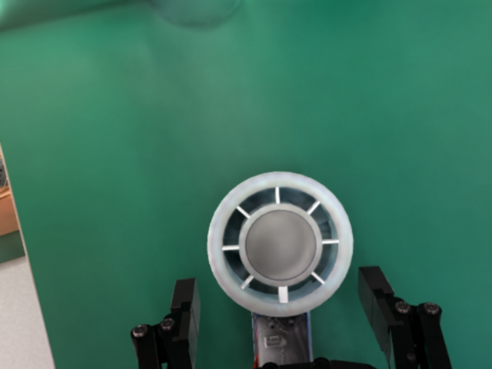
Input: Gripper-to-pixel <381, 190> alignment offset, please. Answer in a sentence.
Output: In its own frame, the gripper should go toward pixel <381, 190> by 64mm right and 16mm up.
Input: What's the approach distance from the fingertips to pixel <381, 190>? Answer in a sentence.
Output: The approach depth from the fingertips to pixel <381, 190> is about 59mm.
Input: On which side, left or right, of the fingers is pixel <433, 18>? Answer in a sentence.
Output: With respect to the fingers, pixel <433, 18> is located on the right.
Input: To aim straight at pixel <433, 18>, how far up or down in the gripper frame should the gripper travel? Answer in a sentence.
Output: In the tool frame, the up-or-down offset from the tool line to pixel <433, 18> is 102mm up.
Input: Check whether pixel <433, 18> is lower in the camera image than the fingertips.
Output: No.
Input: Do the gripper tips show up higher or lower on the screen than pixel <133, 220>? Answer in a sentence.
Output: The gripper tips are lower in the shot.
